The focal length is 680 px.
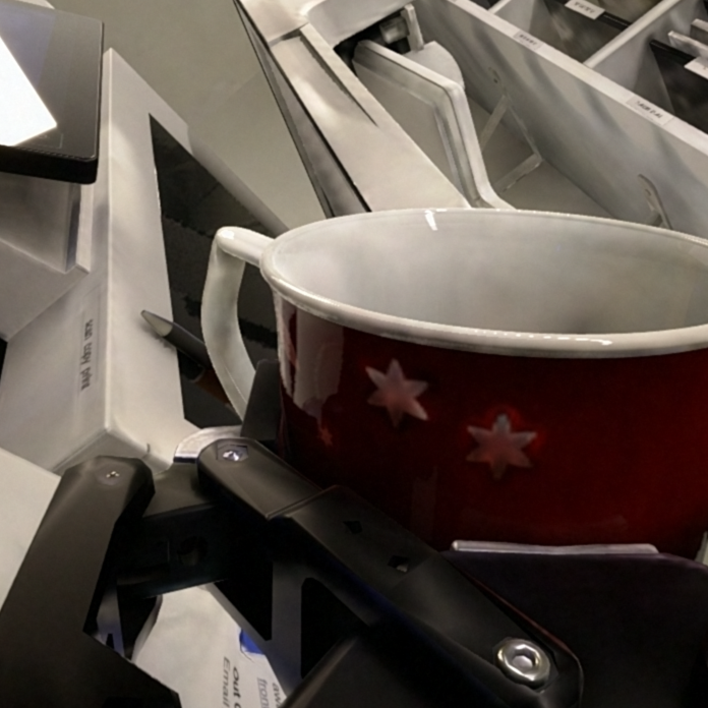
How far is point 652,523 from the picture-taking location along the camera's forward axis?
0.105 m

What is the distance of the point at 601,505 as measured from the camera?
0.331ft

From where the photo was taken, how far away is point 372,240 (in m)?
0.163

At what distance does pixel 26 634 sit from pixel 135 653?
3.2 cm

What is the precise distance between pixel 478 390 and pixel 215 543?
0.050m

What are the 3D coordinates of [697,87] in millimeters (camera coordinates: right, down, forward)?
(354, -275, 702)

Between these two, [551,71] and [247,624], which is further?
[551,71]

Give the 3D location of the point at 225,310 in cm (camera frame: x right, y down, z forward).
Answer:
(-3.5, -1.2, 18.4)

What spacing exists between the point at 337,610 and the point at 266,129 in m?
1.926

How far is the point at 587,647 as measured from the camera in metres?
0.083

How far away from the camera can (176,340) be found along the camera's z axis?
371 mm

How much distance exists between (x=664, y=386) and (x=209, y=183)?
643mm

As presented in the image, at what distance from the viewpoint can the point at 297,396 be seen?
0.390 feet

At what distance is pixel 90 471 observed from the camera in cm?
10.7

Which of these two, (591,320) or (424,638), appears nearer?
(424,638)

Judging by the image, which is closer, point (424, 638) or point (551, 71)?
point (424, 638)

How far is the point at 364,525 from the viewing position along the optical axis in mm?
91
